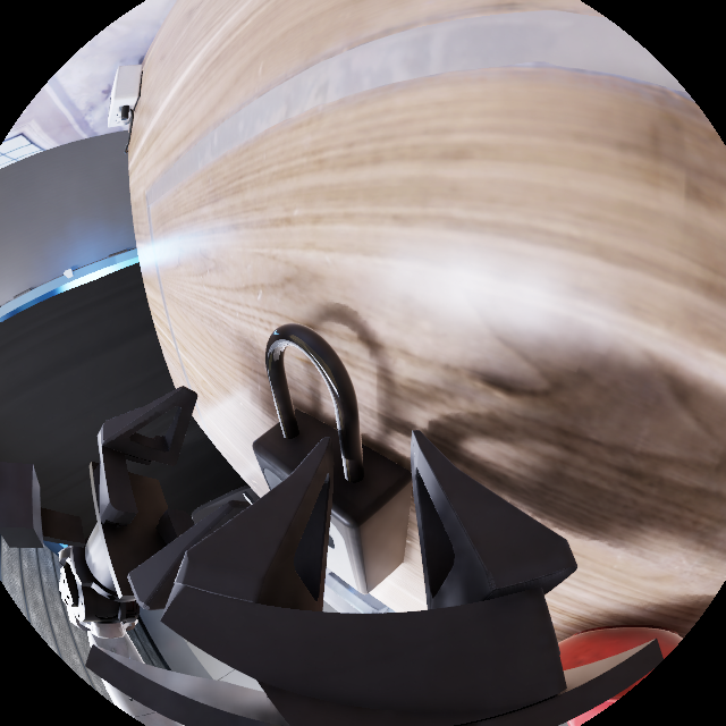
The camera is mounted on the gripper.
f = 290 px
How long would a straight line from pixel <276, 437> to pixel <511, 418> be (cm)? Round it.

approximately 12cm

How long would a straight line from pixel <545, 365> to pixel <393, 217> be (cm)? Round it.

approximately 7cm

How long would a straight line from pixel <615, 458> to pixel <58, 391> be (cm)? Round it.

approximately 206cm

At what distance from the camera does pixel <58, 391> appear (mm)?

approximately 1007mm

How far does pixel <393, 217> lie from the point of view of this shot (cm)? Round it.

approximately 9cm

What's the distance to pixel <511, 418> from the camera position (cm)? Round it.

approximately 9cm

